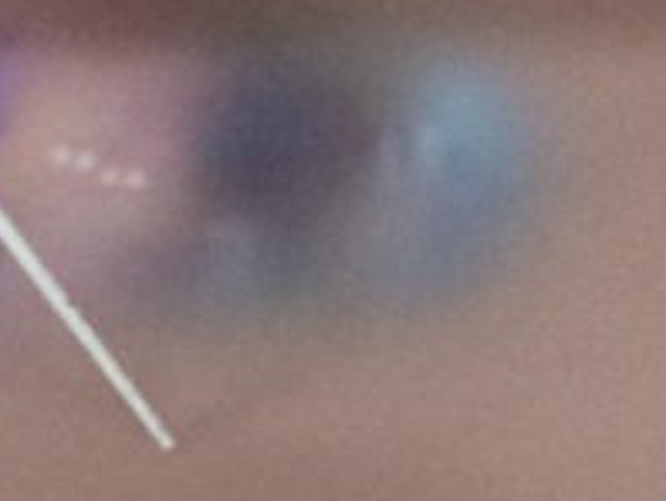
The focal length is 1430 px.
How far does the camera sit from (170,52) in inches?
31.41

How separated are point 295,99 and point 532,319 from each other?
0.178 meters

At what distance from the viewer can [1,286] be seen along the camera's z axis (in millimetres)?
752

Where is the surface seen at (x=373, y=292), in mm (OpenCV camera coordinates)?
(21, 21, 716)

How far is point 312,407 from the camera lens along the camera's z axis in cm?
69.5

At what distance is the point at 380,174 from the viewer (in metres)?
0.745

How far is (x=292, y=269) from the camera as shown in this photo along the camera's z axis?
2.392 feet

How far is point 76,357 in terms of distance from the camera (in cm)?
72.8

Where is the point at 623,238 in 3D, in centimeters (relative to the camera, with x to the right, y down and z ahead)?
(14.4, -0.7, 70.6)

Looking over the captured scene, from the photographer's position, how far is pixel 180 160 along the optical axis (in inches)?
30.21

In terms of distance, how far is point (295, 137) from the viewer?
2.502 feet

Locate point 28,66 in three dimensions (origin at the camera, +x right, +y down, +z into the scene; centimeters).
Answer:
(-15.6, -9.6, 80.8)

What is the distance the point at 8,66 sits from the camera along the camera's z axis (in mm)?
810
